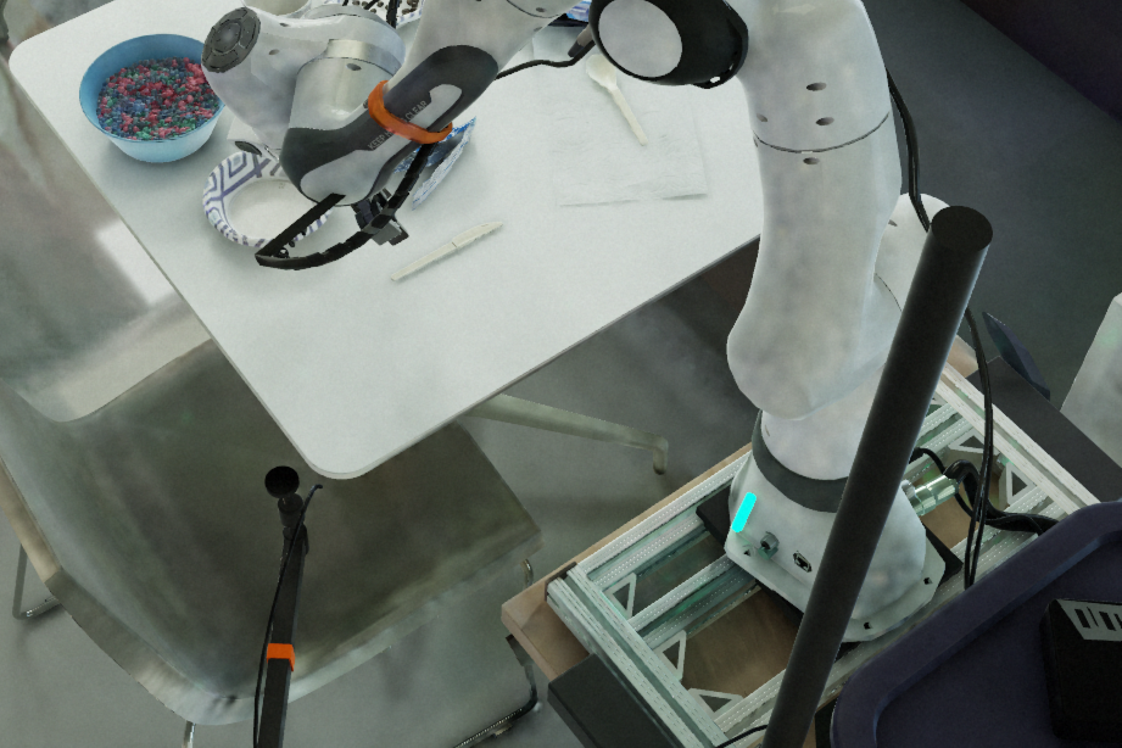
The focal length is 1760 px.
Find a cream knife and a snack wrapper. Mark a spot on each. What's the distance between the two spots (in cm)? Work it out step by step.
Cream knife: pixel (476, 234), depth: about 200.0 cm
Snack wrapper: pixel (462, 132), depth: about 207.2 cm
Difference in the image plane: about 12.4 cm
Depth difference = 207.2 - 200.0 = 7.2 cm
Straight-line distance = sqrt(difference in the image plane^2 + depth difference^2) = sqrt(12.4^2 + 7.2^2) = 14.3 cm
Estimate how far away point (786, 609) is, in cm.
169.5
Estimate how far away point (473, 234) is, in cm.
200.0
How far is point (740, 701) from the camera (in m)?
1.640
